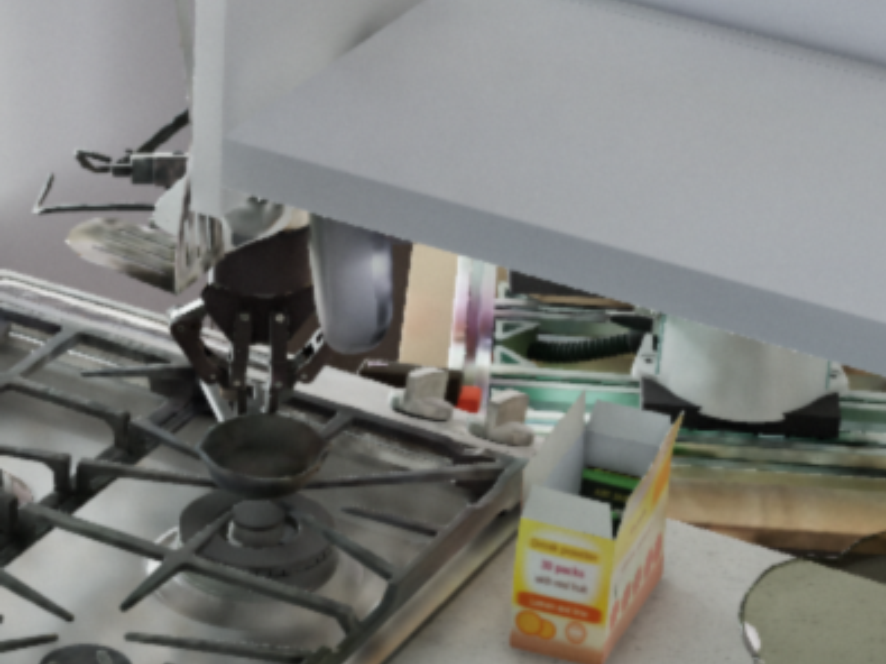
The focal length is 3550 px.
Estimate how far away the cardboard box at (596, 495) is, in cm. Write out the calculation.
Actual size ≈ 19.3 cm
Endpoints: (575, 661), (608, 401)
Apparent size = sqrt((608 - 575)^2 + (661 - 401)^2) = 262 px
Depth = focal length * actual size / apparent size = 3550 * 19.3 / 262 = 261.5 cm
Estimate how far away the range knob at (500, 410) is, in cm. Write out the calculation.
Actual size ≈ 4.0 cm
Endpoints: (500, 392), (500, 444)
Apparent size = 444 - 392 = 52 px
Depth = focal length * actual size / apparent size = 3550 * 4.0 / 52 = 273.1 cm
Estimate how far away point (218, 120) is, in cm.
188.8
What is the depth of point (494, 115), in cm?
194.1
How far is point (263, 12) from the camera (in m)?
1.898
